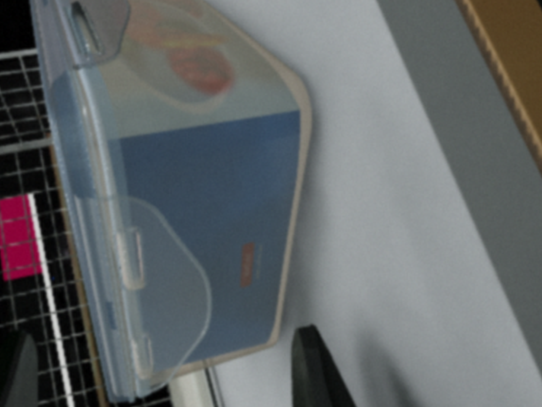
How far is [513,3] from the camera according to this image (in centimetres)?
11.1

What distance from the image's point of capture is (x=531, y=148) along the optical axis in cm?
10.2

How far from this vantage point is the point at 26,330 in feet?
5.404

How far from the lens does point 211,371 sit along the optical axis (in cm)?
30.1

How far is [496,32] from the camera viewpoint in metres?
0.107

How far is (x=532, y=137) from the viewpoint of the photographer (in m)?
0.102
